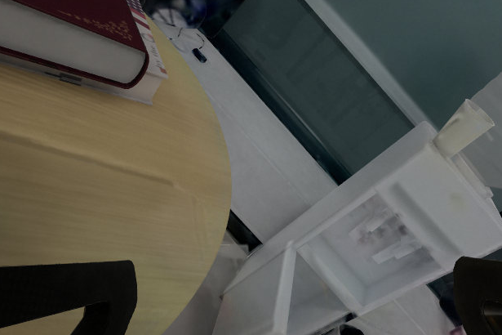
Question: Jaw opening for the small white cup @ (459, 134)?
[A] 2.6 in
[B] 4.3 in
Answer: [A] 2.6 in

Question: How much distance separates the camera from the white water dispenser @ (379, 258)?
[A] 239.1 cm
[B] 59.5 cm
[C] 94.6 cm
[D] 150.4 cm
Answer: [C] 94.6 cm

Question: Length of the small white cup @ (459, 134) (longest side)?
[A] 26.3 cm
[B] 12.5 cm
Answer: [B] 12.5 cm

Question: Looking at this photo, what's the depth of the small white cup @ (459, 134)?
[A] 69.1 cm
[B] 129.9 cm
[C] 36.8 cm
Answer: [A] 69.1 cm

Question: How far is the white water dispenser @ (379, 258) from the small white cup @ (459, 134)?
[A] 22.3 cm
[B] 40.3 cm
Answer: [B] 40.3 cm

